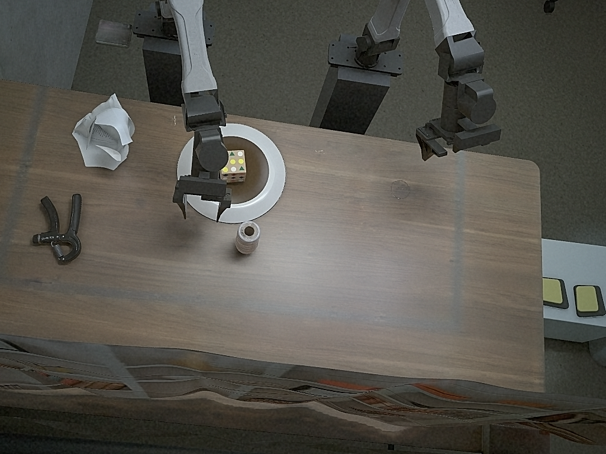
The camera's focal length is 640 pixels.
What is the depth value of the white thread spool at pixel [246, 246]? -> 1.41 m
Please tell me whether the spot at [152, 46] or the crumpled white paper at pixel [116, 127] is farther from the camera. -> the spot at [152, 46]
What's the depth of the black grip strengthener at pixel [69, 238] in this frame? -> 1.40 m
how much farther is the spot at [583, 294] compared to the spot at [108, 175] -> 0.69 m
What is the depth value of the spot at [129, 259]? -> 1.42 m
